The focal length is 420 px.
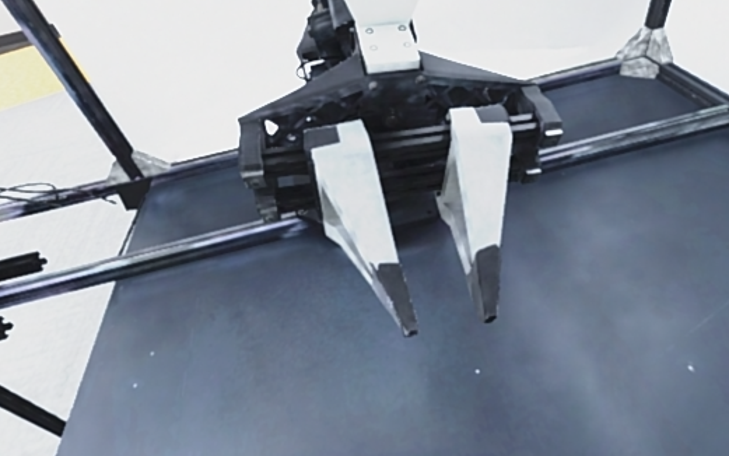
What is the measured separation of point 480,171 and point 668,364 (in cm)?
25.8

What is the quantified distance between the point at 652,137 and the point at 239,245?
49.3 cm

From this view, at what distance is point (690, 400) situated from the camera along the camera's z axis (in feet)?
0.937

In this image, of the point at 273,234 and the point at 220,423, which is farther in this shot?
the point at 273,234

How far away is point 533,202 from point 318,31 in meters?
0.319

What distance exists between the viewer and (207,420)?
0.350 meters

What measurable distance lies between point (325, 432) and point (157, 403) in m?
0.156

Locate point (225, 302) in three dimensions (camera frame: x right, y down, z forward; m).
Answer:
(-0.141, 0.077, 0.438)

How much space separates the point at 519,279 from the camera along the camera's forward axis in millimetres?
387

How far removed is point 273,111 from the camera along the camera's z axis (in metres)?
0.198

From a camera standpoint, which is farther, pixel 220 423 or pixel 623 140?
pixel 623 140

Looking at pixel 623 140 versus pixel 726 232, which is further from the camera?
pixel 623 140

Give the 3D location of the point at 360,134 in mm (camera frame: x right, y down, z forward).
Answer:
(-2, -39, 179)

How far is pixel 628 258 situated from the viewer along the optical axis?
380 millimetres

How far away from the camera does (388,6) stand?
194 millimetres

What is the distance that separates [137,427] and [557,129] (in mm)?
388

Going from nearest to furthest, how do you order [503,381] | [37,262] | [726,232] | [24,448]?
[503,381], [726,232], [37,262], [24,448]

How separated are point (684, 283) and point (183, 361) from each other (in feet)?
1.489

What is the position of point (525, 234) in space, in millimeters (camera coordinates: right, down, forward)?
(166, 7, 425)

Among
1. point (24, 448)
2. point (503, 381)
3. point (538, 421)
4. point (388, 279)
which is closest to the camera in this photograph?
point (388, 279)

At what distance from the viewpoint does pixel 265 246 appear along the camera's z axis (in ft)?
1.596

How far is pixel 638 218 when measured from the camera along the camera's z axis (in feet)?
1.345

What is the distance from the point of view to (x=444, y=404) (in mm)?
319
